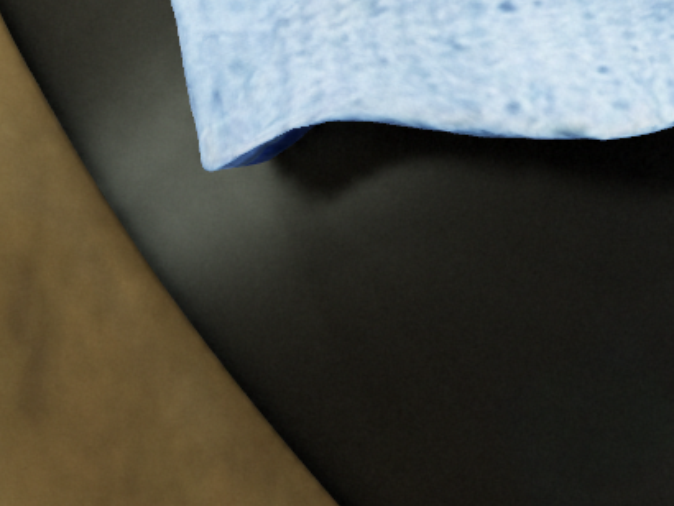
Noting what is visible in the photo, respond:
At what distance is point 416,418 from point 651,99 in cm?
11.8

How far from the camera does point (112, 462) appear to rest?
0.148 metres

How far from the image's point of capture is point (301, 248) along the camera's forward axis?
167mm

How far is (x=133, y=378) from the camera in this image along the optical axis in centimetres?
16.6

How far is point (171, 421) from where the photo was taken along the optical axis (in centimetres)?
17.0

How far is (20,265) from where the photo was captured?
151mm

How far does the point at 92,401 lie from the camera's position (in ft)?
0.500

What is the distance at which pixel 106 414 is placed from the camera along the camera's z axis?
0.154 meters

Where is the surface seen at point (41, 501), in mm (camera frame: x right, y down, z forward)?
(-73, 52, 127)

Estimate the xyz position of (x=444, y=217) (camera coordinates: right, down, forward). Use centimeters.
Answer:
(2.6, -0.9, 14.7)

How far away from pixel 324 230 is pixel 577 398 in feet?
0.269

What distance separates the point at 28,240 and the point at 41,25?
0.216ft

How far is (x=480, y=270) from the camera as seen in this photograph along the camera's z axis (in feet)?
0.489

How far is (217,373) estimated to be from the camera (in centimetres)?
19.1

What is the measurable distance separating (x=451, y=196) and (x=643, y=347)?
6.2 cm

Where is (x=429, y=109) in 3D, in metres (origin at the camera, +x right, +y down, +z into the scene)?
(0.016, -0.027, 0.113)
